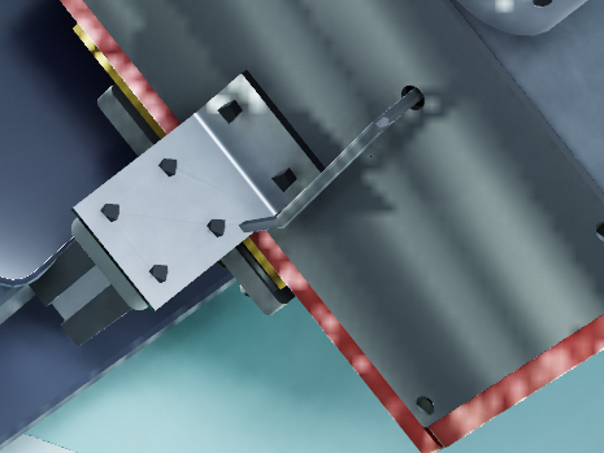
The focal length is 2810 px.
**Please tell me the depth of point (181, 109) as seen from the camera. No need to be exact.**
~59 cm

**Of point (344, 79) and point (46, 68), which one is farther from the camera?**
point (46, 68)

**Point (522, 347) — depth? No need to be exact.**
~57 cm

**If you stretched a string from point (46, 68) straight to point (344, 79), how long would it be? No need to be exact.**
~11 cm

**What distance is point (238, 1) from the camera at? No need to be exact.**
~57 cm

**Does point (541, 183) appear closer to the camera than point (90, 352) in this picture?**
yep

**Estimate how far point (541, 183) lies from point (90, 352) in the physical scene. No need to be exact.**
~17 cm

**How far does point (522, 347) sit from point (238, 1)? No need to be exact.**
~9 cm

